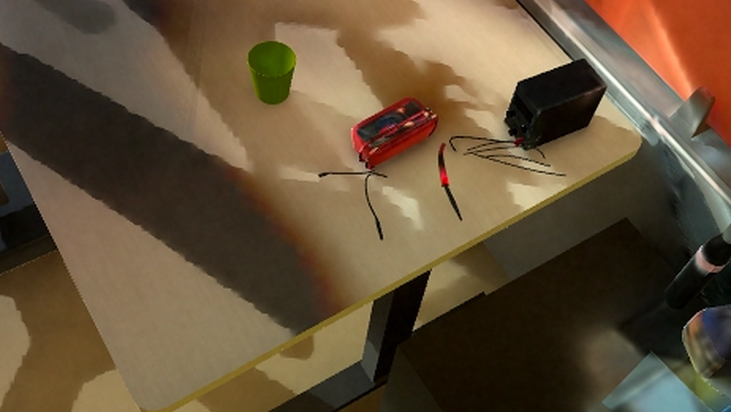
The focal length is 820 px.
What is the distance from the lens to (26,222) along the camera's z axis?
188.1 cm

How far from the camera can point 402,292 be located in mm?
1492

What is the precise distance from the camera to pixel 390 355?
5.753ft

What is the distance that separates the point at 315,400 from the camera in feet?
5.92

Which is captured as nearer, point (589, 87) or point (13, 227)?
point (589, 87)

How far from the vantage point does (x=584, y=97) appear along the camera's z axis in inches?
51.18

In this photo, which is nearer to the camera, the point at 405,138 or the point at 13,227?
the point at 405,138

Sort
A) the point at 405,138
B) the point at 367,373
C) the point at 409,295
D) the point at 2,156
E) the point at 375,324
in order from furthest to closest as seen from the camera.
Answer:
the point at 2,156 > the point at 367,373 > the point at 375,324 > the point at 409,295 > the point at 405,138

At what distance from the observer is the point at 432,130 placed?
4.429 ft

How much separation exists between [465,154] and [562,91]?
18.3 centimetres

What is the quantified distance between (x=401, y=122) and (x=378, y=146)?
61 mm

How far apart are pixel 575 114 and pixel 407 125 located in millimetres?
279

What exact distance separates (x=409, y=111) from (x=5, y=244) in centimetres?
104.2

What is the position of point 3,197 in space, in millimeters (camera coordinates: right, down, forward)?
(-785, -18, 1815)

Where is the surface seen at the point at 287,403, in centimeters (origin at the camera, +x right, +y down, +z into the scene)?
(-17.1, 43.4, 179.7)

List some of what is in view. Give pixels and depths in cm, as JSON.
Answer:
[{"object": "red pouch", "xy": [382, 130], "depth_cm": 128.8}, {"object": "green plastic cup", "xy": [276, 78], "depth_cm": 129.5}]

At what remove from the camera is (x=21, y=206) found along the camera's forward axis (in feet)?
6.24

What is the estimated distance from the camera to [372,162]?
129.6cm
